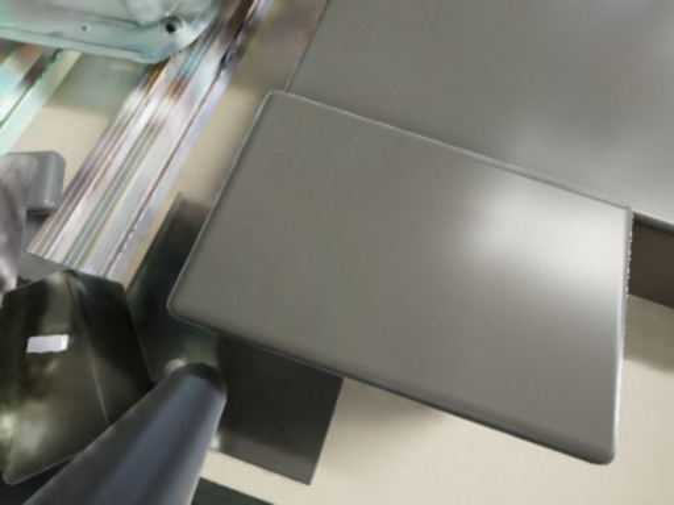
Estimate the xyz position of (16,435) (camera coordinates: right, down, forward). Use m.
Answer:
(-0.149, 0.086, 0.145)

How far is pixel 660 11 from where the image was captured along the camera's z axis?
0.639 ft

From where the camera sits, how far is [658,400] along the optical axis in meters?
0.22

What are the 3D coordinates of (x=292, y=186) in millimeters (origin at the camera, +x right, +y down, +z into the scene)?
(-18, -28, 130)

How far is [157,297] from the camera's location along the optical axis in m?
0.21

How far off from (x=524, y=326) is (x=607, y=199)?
0.239ft

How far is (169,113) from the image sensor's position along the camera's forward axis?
217 millimetres

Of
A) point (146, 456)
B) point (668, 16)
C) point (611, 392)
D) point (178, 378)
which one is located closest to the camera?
point (146, 456)

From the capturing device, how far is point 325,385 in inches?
8.05

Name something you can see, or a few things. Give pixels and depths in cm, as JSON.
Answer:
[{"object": "dark grey box", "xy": [507, 246], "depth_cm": 12.9}]

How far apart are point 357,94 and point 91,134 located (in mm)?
225

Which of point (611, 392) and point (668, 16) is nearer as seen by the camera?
point (611, 392)

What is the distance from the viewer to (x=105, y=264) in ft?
0.70

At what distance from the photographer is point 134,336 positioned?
0.20 m

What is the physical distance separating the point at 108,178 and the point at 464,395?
24.7 cm

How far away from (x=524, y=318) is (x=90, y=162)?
0.865 ft

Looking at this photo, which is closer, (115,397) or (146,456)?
(146,456)

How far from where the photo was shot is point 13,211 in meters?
0.17
